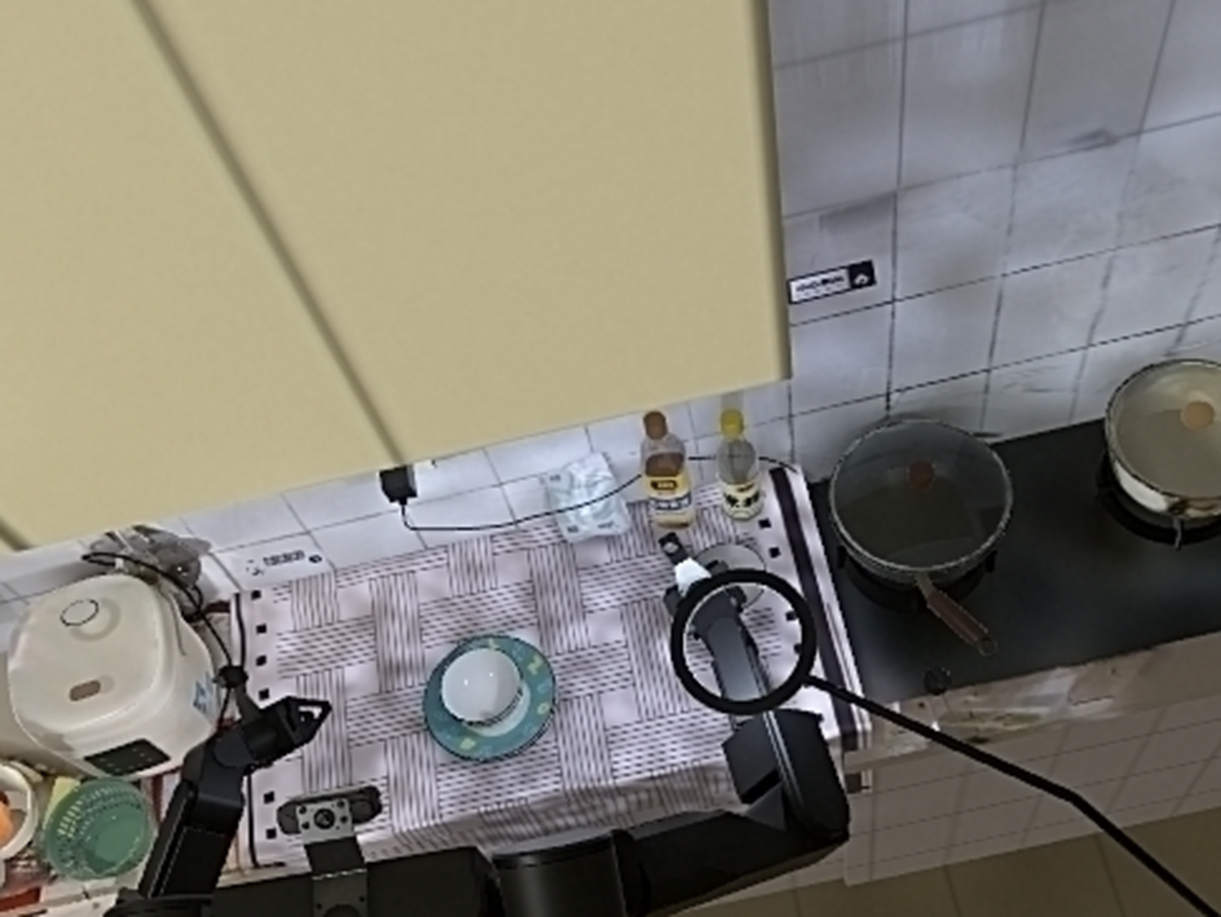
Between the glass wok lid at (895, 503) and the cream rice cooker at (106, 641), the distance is 1.12 m.
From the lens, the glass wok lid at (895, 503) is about 1.85 m away.
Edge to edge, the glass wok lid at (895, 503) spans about 0.26 m.
